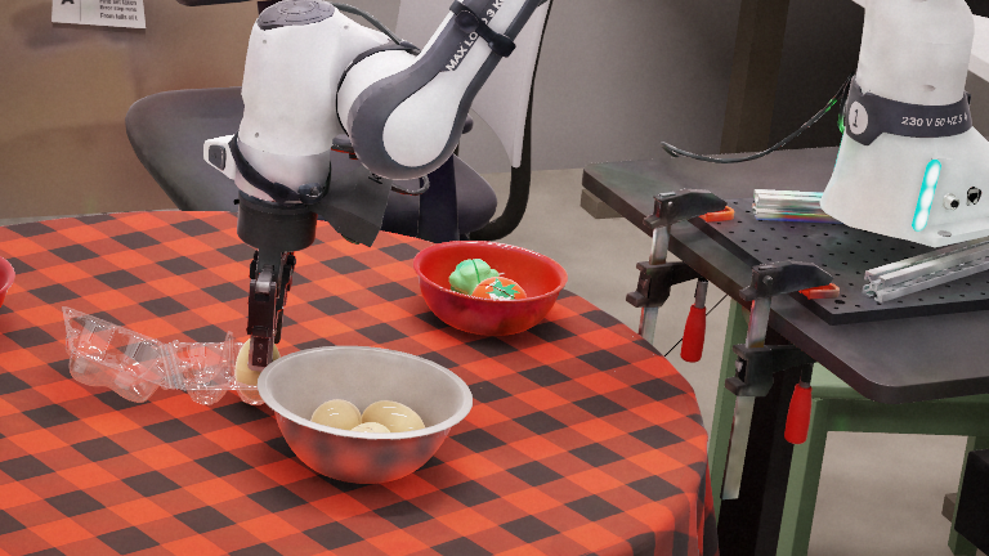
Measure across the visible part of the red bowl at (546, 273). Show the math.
True size ≈ 14.6 cm
Edges: (421, 288), (562, 288)
Apparent size = 562 − 421 = 141 px
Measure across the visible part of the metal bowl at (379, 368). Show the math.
True size ≈ 17.5 cm
Edges: (275, 415), (467, 415)
Apparent size = 467 − 275 = 192 px
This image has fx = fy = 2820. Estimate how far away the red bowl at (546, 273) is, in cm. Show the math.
Depth = focal length × true size ÷ apparent size = 2820 × 14.6 ÷ 141 = 292.0 cm
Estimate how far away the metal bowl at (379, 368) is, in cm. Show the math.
Depth = focal length × true size ÷ apparent size = 2820 × 17.5 ÷ 192 = 257.0 cm
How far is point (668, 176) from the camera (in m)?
3.133
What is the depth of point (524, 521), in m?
2.542
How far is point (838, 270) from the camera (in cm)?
288.6
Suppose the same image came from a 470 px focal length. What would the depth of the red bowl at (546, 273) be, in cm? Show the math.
Depth = focal length × true size ÷ apparent size = 470 × 14.6 ÷ 141 = 48.7 cm
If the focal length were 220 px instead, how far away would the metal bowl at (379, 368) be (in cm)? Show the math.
Depth = focal length × true size ÷ apparent size = 220 × 17.5 ÷ 192 = 20.1 cm
